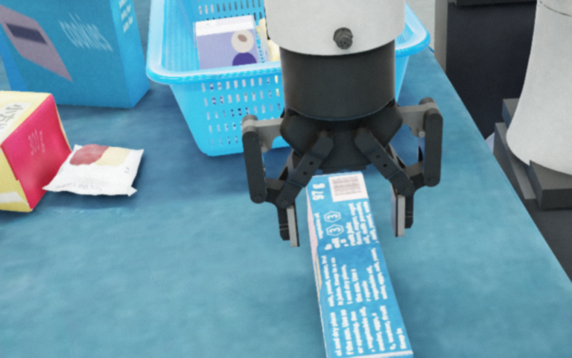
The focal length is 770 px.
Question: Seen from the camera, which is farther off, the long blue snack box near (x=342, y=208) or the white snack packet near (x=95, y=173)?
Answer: The white snack packet.

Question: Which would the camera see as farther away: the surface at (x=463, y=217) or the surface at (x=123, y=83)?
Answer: The surface at (x=123, y=83).

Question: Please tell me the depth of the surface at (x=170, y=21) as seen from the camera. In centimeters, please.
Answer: 87.5 centimetres.

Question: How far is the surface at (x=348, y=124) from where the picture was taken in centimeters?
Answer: 51.9 centimetres.

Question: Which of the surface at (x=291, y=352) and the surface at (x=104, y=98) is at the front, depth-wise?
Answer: The surface at (x=291, y=352).

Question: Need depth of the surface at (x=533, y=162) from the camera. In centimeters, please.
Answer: 68.8 centimetres.

